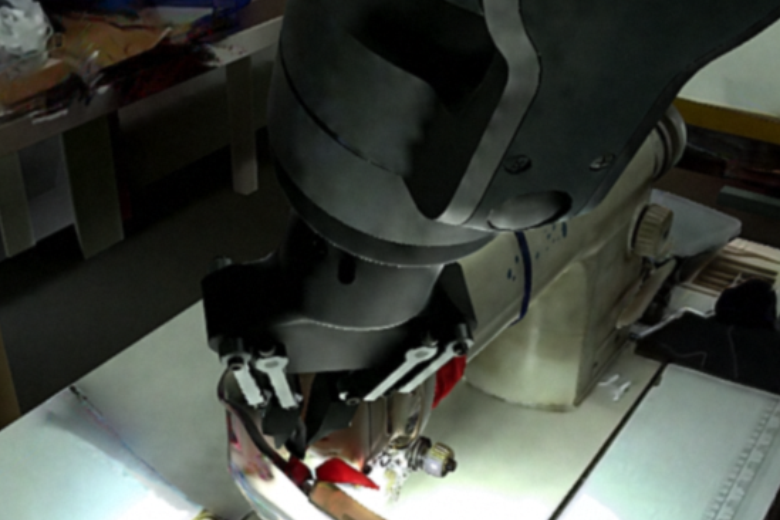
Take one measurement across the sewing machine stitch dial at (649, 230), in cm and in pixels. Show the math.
Real span ≈ 4.3 cm
Edge pixels: (643, 255), (656, 203)
Span in pixels = sqrt((656 - 643)^2 + (255 - 203)^2) = 54 px
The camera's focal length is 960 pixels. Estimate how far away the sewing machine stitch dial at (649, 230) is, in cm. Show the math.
Depth = focal length * real span / span in pixels = 960 * 4.3 / 54 = 76.4 cm
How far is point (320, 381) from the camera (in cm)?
38.3
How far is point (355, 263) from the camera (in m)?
0.26
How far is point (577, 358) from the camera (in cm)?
77.2
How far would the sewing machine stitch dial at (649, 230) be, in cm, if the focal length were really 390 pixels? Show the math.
Depth = focal length * real span / span in pixels = 390 * 4.3 / 54 = 31.1 cm
